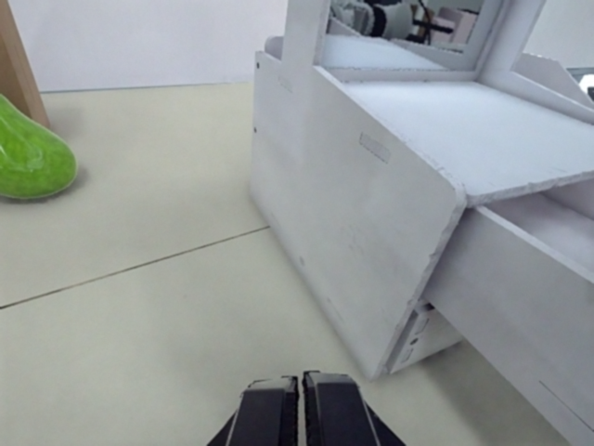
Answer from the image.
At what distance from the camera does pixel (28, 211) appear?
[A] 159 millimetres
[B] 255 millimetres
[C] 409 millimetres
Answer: B
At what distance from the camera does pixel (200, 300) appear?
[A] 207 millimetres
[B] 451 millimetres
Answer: A
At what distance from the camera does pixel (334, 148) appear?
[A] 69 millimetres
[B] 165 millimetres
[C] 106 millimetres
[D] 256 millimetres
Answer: B
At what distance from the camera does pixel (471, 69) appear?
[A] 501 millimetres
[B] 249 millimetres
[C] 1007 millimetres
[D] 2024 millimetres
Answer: B
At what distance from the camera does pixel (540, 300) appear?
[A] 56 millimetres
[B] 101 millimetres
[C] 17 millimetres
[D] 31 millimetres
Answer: B
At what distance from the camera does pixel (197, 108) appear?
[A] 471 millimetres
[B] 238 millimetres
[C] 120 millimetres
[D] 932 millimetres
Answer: A
